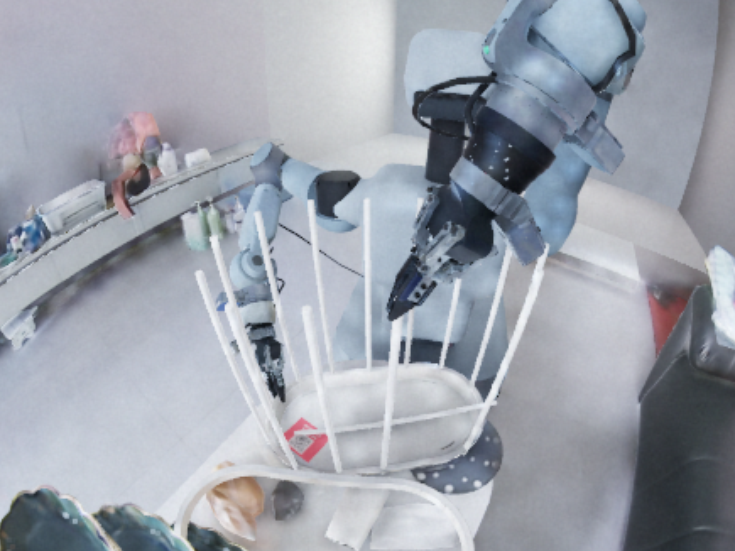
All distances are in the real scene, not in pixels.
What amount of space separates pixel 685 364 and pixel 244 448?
4.227ft

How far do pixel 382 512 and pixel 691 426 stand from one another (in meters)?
0.871

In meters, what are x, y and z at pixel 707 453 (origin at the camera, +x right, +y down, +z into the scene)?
(0.867, 0.459, 0.470)

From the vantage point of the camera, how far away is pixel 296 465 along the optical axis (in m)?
0.527

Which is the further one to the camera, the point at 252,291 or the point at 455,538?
the point at 252,291

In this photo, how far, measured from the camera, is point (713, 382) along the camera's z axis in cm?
63.1

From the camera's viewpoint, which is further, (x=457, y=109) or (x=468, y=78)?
(x=457, y=109)

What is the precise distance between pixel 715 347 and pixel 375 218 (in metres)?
1.062

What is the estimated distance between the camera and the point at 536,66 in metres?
0.174

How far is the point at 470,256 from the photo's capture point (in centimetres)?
23.8

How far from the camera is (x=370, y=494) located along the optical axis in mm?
460

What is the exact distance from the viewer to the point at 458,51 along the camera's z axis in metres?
0.431

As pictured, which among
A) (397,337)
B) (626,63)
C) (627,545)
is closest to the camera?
(626,63)

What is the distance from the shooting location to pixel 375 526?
464 mm

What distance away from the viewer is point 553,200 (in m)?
0.539

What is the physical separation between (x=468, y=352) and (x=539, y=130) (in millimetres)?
855

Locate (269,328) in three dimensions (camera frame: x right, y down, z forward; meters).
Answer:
(-0.204, 0.110, 0.683)
